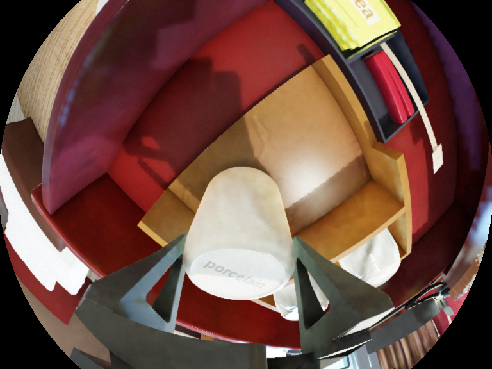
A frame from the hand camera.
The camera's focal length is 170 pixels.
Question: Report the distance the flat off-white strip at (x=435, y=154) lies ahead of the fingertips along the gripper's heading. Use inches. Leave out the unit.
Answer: 1.2

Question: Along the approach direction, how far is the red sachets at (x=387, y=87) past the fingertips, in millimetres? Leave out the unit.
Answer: 51

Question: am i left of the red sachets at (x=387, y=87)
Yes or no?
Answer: yes

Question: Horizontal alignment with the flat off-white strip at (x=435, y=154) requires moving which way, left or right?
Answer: right

